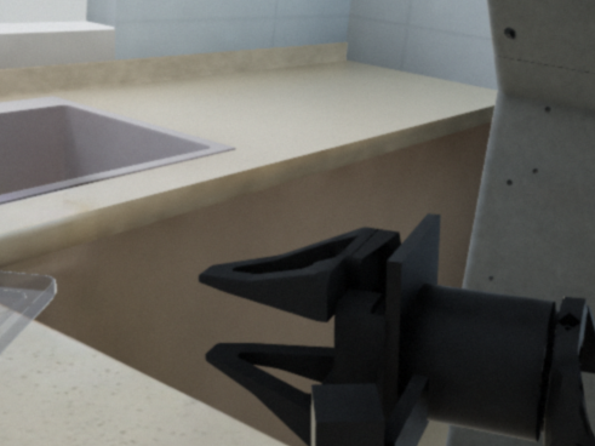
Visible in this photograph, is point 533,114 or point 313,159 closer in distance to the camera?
point 533,114

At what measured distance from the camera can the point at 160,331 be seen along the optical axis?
1228mm

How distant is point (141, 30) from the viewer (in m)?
1.795

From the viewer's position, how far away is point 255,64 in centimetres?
214.1

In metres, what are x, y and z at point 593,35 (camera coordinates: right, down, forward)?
(0.183, -0.116, 0.516)

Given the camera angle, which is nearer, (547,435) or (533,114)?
(547,435)

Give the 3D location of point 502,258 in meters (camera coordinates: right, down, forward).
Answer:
(0.153, 0.027, 0.628)

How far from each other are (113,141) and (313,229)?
0.388 metres

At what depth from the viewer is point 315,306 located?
1.094 feet

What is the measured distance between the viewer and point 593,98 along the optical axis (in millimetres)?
557

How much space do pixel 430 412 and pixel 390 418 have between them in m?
0.057

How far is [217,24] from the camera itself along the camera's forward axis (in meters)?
1.991

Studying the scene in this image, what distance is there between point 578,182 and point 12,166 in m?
1.132

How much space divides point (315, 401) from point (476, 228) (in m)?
0.385

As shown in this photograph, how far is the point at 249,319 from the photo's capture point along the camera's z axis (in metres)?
1.416

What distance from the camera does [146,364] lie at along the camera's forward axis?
122.1 centimetres

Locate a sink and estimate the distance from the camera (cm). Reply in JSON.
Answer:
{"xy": [75, 135], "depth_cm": 153.8}

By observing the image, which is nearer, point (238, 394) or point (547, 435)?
point (547, 435)
